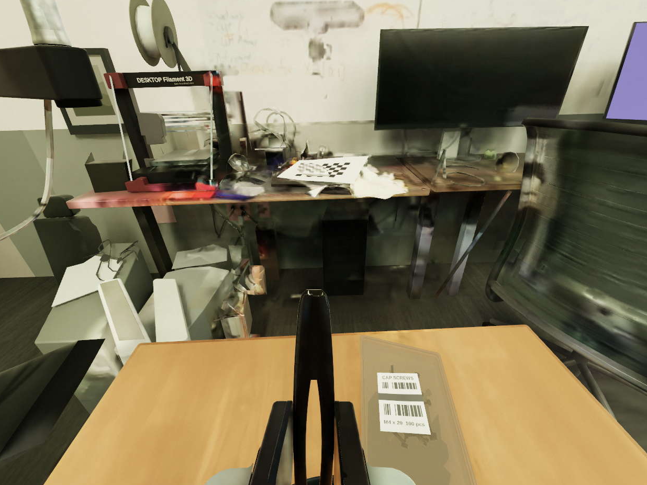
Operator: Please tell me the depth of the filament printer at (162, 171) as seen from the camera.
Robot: Roughly 40.0 inches.
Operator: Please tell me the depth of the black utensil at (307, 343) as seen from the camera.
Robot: Roughly 3.9 inches.
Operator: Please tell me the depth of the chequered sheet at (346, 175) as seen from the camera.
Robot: Roughly 40.5 inches.
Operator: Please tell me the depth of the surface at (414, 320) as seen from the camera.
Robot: Roughly 56.3 inches.
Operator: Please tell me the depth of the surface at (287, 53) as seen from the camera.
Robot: Roughly 49.6 inches.
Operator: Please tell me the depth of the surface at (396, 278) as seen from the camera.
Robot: Roughly 68.7 inches.
